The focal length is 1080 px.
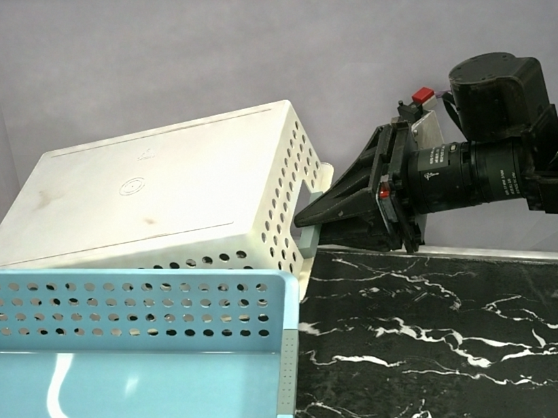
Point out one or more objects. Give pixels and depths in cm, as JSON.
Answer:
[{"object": "white basket", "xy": [209, 200], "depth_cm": 89.0}, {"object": "blue basket", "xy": [97, 363], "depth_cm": 86.8}]

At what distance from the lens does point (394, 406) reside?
3.053 feet

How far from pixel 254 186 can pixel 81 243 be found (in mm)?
156

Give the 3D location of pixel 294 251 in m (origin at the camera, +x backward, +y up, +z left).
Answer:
(-0.904, -0.035, -0.013)

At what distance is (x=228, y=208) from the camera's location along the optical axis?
87.0 centimetres

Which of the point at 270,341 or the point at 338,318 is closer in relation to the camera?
the point at 270,341

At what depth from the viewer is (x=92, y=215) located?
940 mm

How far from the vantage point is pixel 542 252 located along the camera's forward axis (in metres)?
1.101

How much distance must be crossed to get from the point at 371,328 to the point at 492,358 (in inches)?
4.50

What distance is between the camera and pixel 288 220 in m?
0.909

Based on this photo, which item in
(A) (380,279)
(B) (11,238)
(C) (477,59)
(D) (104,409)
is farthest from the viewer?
(A) (380,279)

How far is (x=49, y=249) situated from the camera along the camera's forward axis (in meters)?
0.920

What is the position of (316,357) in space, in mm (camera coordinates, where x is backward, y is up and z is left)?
(-980, -135, -34)

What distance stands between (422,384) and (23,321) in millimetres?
347

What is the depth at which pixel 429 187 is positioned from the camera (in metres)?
0.909

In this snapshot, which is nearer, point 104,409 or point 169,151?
point 104,409

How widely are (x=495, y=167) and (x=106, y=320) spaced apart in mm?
340

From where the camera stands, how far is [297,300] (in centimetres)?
79.8
